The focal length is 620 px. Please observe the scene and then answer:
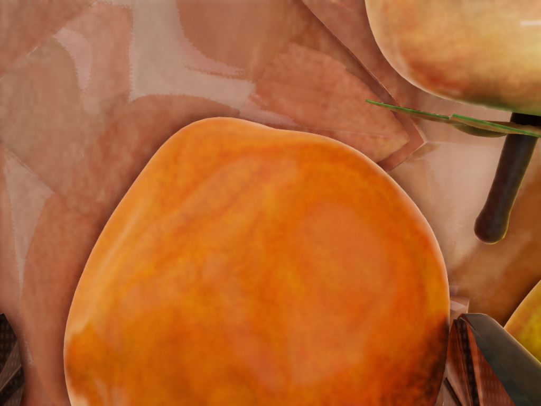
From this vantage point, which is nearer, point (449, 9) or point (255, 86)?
point (449, 9)

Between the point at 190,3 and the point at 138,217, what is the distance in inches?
1.78

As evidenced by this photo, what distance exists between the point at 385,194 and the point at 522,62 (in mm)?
29

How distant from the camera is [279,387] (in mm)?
76

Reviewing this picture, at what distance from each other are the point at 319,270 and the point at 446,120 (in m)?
0.028

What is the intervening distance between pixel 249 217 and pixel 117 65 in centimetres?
4.4

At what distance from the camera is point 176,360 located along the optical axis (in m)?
0.075

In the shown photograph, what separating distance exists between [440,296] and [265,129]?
0.036 meters

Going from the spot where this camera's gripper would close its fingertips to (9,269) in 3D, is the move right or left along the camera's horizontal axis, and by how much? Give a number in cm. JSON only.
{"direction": "left", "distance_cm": 3.8}

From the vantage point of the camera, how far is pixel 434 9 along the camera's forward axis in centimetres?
7.0

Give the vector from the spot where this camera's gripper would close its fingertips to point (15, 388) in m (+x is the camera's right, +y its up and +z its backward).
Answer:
(-0.035, -0.006, -0.004)

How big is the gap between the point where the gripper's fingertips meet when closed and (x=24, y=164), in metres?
0.049

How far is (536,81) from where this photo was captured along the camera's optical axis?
0.069 metres

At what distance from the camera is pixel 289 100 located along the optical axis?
11.9cm

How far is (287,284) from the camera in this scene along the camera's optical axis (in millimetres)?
80

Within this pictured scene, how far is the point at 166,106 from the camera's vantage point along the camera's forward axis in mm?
113

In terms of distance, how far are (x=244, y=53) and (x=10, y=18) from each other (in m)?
0.041

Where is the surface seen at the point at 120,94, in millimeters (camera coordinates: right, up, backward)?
(-27, 19, -109)

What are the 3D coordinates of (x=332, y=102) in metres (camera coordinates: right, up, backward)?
(0.012, 0.020, -0.120)

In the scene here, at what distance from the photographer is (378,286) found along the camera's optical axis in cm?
8.5

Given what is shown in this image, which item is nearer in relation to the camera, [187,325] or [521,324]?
[187,325]

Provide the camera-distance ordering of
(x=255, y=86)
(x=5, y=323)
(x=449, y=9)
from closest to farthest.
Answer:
(x=449, y=9) → (x=5, y=323) → (x=255, y=86)

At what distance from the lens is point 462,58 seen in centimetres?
7.1

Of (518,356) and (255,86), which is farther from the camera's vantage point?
(255,86)

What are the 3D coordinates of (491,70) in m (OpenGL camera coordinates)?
(0.025, 0.015, -0.070)

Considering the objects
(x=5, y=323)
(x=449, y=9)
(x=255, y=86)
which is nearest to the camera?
(x=449, y=9)

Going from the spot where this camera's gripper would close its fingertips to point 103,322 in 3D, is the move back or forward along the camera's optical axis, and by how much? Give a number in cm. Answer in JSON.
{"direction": "back", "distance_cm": 1.7}
